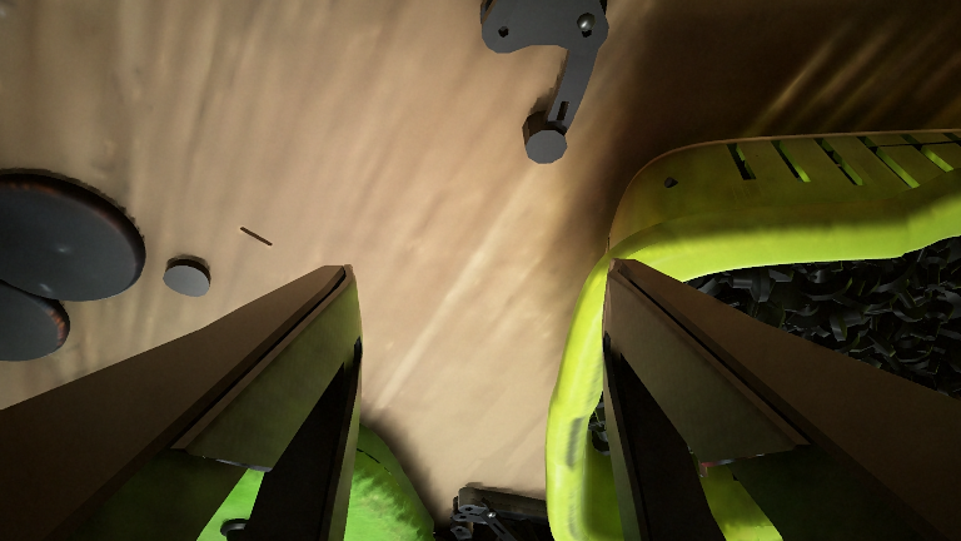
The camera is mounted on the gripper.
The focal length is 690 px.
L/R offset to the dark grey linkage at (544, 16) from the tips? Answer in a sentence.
The left/right displacement of the dark grey linkage at (544, 16) relative to the tool tip is 0.014m to the right.
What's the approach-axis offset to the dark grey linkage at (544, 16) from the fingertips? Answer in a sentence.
Depth-wise, along the approach, the dark grey linkage at (544, 16) lies in front of the fingers by 0.075m.
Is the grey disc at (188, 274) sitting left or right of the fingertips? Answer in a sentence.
To reach the grey disc at (188, 274), the hand has to go left.
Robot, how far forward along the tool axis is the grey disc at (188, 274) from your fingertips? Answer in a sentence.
Looking down the gripper's axis, the fingertips are behind the grey disc at (188, 274) by 0.098m.
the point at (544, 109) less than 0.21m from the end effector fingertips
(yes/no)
yes
